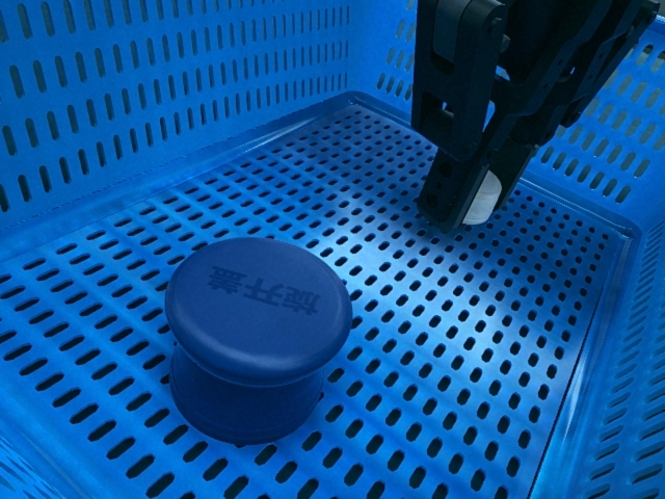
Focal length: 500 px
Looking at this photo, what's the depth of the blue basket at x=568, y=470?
15.5 cm

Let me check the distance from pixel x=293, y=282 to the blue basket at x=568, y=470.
10.4 cm

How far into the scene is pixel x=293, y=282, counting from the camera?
13.9 cm

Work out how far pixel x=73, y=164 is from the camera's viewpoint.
18.8 cm

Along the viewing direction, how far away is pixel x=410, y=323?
19.2 cm

